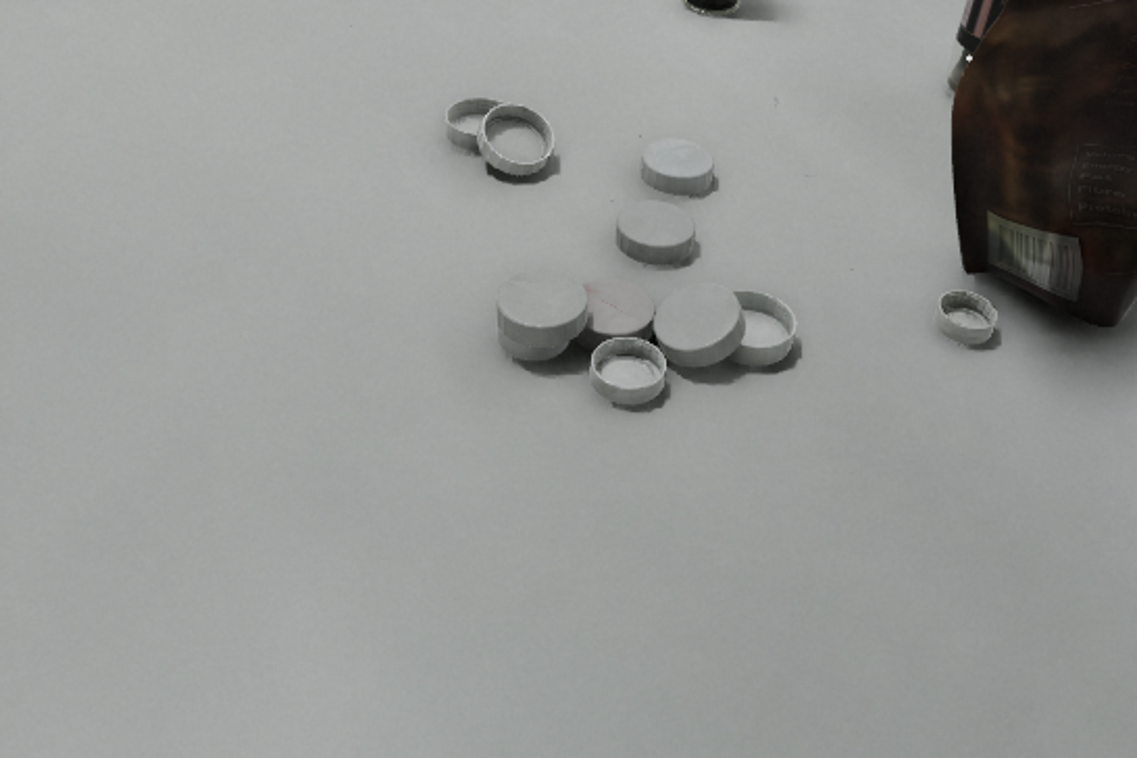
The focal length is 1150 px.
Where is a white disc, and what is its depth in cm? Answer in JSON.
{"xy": [552, 302], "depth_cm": 49.2}
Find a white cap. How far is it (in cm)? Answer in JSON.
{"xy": [657, 165], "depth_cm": 61.1}
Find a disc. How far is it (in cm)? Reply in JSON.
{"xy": [706, 336], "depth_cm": 49.4}
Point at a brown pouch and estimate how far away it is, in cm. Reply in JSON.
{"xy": [1102, 146], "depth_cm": 52.9}
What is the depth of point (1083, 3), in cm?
46.9
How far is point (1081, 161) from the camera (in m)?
0.533
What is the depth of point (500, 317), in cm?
48.9
